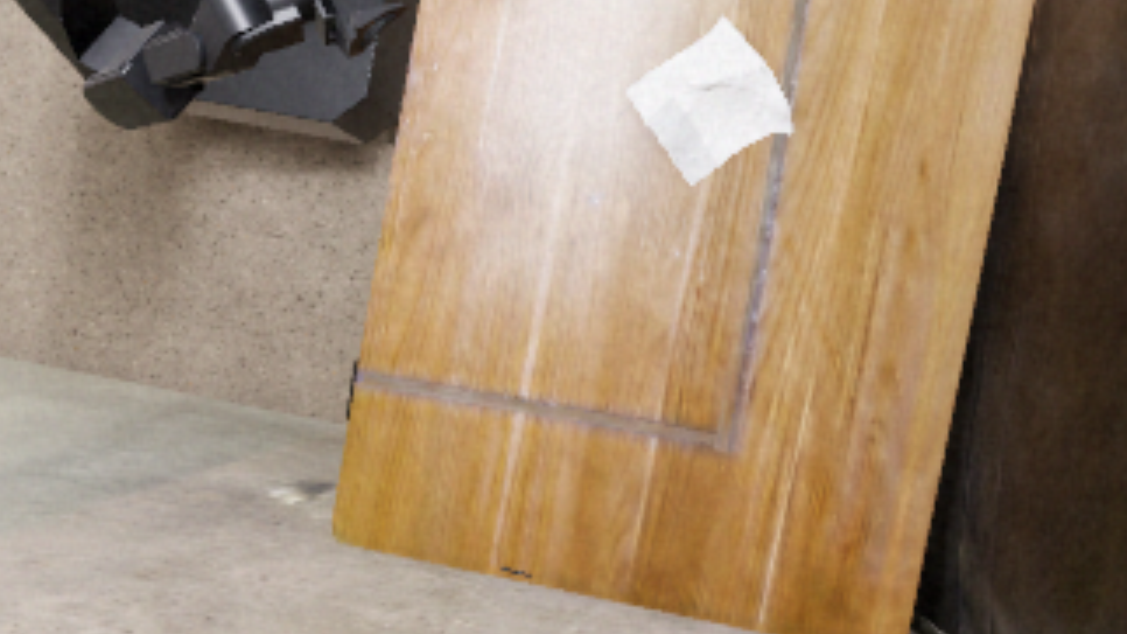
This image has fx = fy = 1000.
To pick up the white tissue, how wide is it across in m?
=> Around 0.15 meters across.
